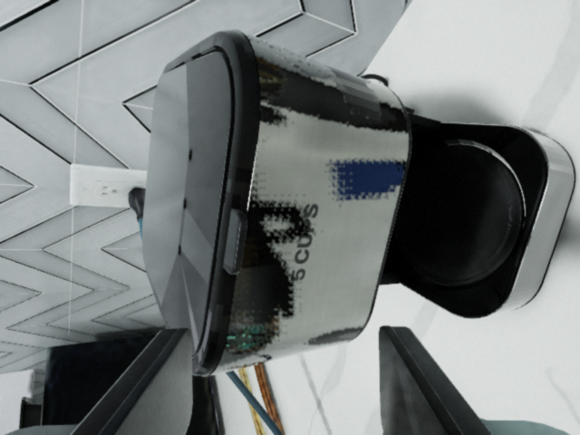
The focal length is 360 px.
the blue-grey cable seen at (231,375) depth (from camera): 42.0 centimetres
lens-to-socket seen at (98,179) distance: 45.1 centimetres
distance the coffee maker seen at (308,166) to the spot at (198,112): 5.6 centimetres
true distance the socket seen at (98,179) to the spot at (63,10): 20.6 centimetres
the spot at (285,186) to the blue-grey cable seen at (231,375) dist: 36.2 centimetres
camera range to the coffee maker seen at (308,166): 12.8 centimetres
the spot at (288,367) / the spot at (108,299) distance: 41.3 centimetres
